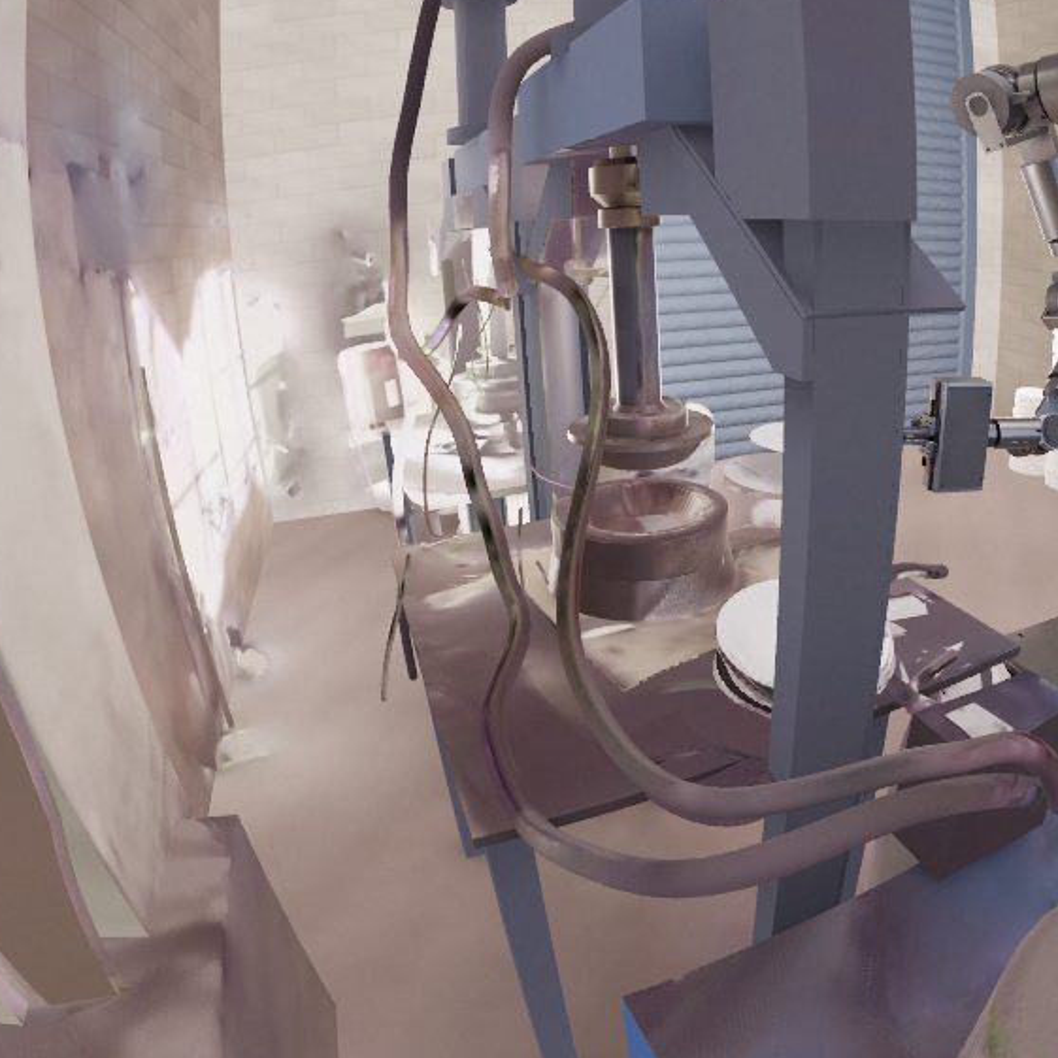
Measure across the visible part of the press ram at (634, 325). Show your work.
Real size ~ 32.1 cm
Edge pixels: (603, 158), (661, 469)
Size in the image = sqrt((661 - 603)**2 + (469 - 158)**2) = 316 px
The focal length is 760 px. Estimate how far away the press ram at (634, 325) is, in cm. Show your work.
Distance from the camera = focal length * real size / size in the image = 760 * 32.1 / 316 = 77.2 cm
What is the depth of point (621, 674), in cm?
69.8
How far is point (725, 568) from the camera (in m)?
0.840
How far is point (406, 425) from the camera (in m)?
1.245
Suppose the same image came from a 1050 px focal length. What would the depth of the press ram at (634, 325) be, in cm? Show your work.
Distance from the camera = focal length * real size / size in the image = 1050 * 32.1 / 316 = 106.7 cm
